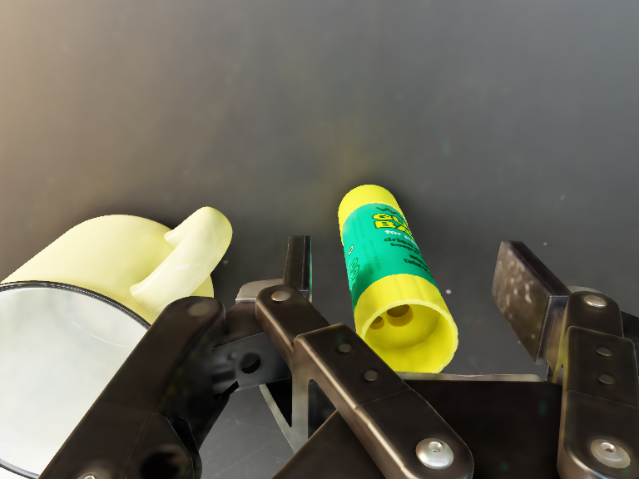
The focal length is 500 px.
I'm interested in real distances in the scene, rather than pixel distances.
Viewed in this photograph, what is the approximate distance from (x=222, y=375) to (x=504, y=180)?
0.185 m

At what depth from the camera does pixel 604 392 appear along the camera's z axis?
86mm

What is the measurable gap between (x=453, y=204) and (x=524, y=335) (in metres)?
0.118

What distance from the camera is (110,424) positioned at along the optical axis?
81 millimetres

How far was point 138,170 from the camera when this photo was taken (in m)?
0.244

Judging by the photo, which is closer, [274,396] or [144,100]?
[274,396]

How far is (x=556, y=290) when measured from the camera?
0.132m

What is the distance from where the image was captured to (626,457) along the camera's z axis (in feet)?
0.237

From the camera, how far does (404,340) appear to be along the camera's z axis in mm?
167

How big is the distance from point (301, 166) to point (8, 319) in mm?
148

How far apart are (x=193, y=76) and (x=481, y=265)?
0.172m

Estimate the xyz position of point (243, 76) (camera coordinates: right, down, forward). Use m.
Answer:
(-0.035, -0.074, 0.228)

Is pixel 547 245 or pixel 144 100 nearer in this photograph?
pixel 144 100

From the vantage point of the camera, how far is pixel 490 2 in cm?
21.8

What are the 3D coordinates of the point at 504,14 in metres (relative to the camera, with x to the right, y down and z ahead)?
(0.081, -0.098, 0.219)

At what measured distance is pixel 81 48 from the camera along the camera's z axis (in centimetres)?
22.2

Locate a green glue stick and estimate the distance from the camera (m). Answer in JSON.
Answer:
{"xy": [388, 277], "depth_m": 0.157}

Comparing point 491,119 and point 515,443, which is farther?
point 491,119
